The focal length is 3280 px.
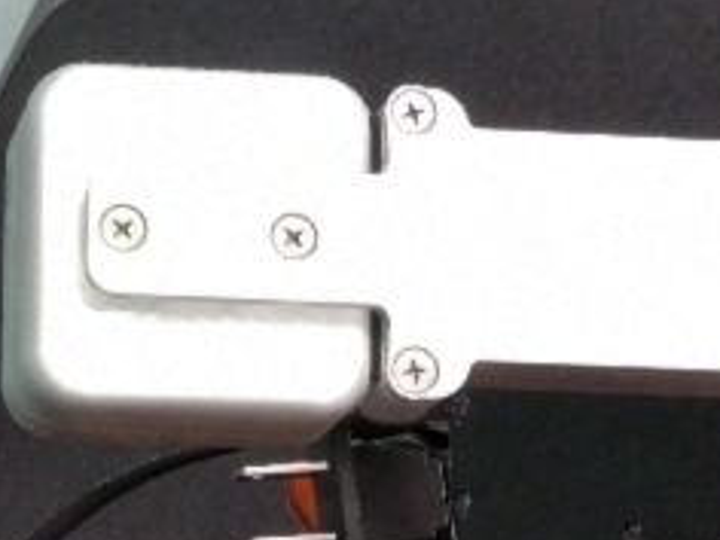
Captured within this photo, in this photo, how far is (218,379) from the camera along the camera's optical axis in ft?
1.248

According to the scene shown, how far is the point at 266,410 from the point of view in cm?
38.2

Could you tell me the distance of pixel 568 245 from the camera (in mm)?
390

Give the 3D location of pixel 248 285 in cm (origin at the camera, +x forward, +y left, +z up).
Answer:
(38.1, 1.3, -0.2)

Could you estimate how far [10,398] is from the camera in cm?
39.3

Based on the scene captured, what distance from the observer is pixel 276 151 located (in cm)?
38.8

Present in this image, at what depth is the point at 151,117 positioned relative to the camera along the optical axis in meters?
0.385

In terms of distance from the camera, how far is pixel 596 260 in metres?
0.390

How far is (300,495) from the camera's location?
0.609m

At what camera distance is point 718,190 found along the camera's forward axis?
1.297ft
